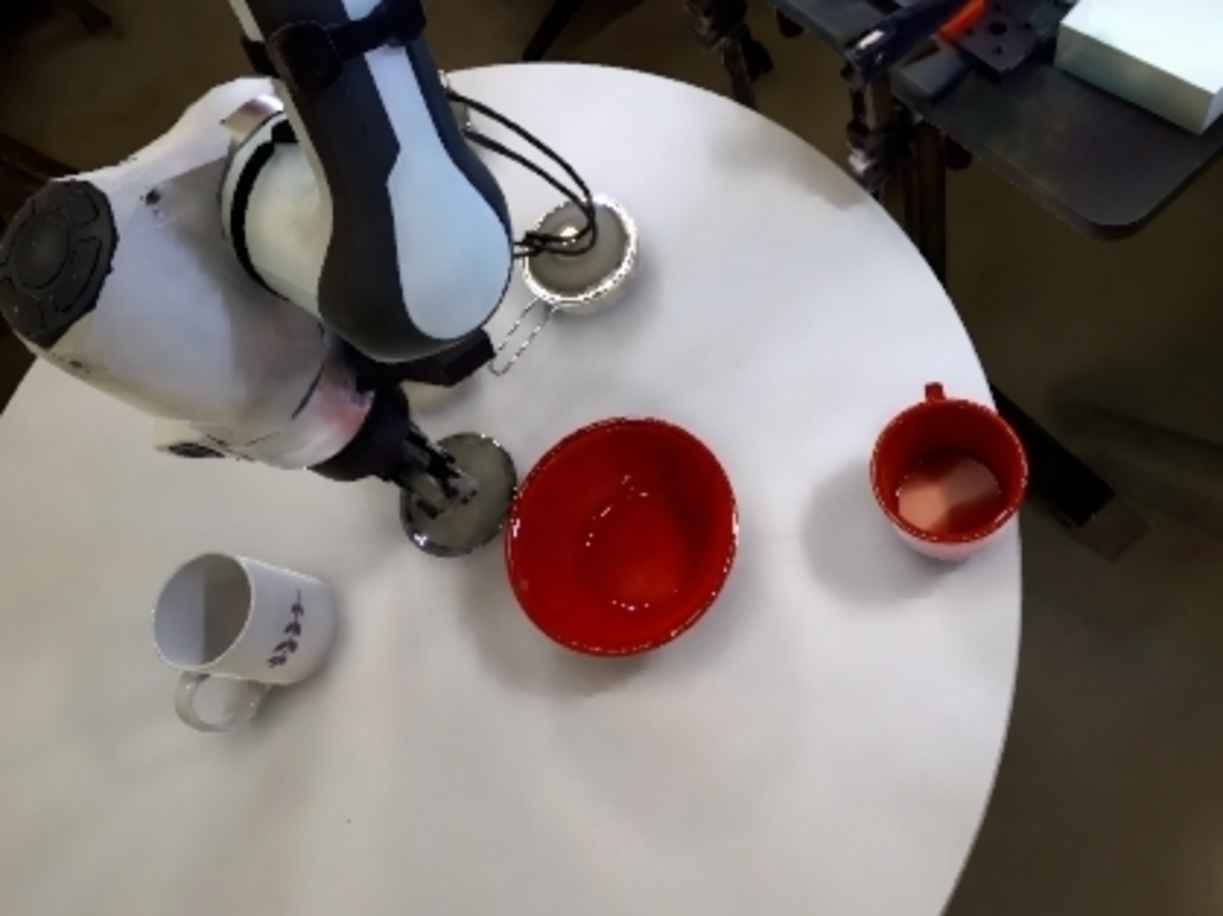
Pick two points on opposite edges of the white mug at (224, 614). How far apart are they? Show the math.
True size ~ 10.8 cm
Opposite edges: (184, 562), (276, 682)
Apparent size = sqrt((276 - 184)**2 + (682 - 562)**2) = 151 px
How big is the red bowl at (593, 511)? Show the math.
True size ~ 16.2 cm
Opposite edges: (621, 417), (621, 655)
Apparent size = 655 - 417 = 238 px
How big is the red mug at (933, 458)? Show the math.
True size ~ 9.3 cm
Opposite edges: (893, 418), (1003, 529)
Apparent size = sqrt((1003 - 893)**2 + (529 - 418)**2) = 156 px
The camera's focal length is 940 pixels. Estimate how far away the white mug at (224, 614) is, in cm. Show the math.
Depth = focal length * true size / apparent size = 940 * 10.8 / 151 = 67.2 cm
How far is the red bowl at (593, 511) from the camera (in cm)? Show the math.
Depth = focal length * true size / apparent size = 940 * 16.2 / 238 = 64.0 cm
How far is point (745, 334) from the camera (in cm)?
72.3
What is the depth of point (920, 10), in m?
0.60
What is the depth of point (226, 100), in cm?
45.1
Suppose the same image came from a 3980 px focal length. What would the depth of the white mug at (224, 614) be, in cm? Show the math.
Depth = focal length * true size / apparent size = 3980 * 10.8 / 151 = 284.7 cm
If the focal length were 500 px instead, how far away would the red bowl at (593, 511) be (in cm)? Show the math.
Depth = focal length * true size / apparent size = 500 * 16.2 / 238 = 34.0 cm
